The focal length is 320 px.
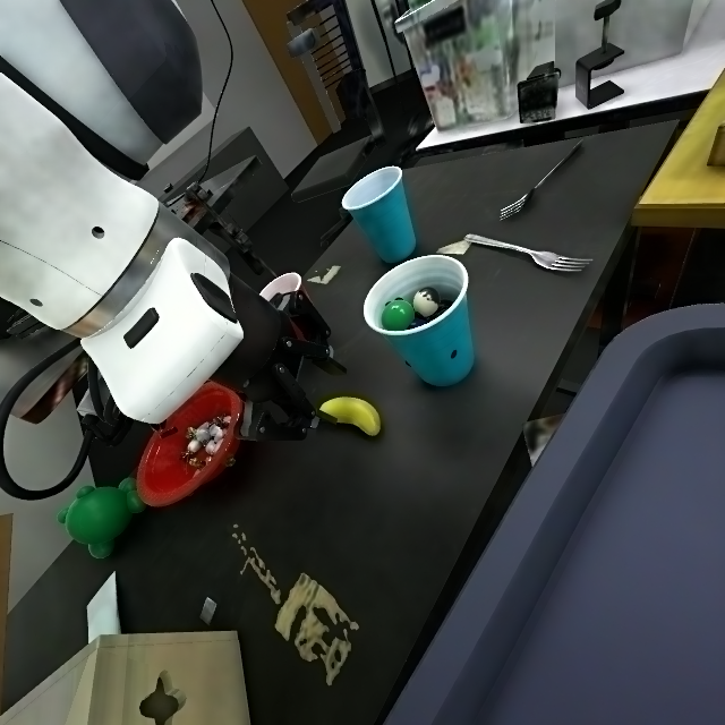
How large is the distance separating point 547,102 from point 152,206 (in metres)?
0.907

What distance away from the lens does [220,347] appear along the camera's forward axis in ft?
0.472

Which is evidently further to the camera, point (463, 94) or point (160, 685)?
point (463, 94)

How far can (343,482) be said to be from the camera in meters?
0.335

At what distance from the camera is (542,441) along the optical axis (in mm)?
177

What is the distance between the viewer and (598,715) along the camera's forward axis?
0.339 feet

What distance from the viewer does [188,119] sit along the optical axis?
207 mm

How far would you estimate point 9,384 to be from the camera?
51.6 cm

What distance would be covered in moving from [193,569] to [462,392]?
0.362m

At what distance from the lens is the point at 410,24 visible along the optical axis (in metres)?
0.769

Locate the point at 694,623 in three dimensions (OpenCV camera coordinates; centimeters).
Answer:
(10.8, 8.5, 10.2)

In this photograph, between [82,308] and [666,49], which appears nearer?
[82,308]

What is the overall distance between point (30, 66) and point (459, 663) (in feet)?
1.049

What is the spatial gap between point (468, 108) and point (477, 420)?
944 millimetres

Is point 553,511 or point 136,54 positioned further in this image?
point 136,54

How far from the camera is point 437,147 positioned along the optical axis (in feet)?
3.079

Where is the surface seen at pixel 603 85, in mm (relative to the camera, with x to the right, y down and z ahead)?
(529, -609, 693)
